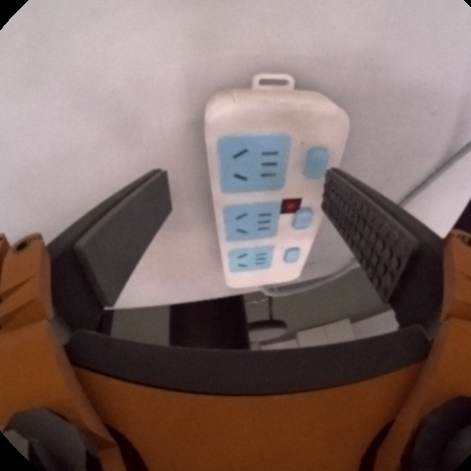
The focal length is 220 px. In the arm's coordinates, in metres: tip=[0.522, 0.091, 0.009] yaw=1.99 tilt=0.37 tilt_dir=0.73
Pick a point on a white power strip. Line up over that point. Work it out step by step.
White power strip: at (259, 247)
Where the gripper would land: (245, 176)
Error right in the picture: about 0.009 m
Error up in the picture: about -0.061 m
Picture right, in the arm's axes = (cos(yaw), sin(yaw)) = (cos(1.99), sin(1.99)) = (-0.407, 0.913)
Picture up, in the arm's axes = (-sin(yaw), cos(yaw)) = (-0.913, -0.407)
Move = error right * picture right + error up * picture up = 0.009 * (-0.407, 0.913) + (-0.061) * (-0.913, -0.407) = (0.052, 0.033) m
Goal = tip + move = (0.522, 0.091) + (0.052, 0.033) = (0.574, 0.124) m
Length of the move = sqrt(0.052^2 + 0.033^2) = 0.062 m
Lined up to begin with (within 0.02 m)? 0.062 >= 0.02, so no
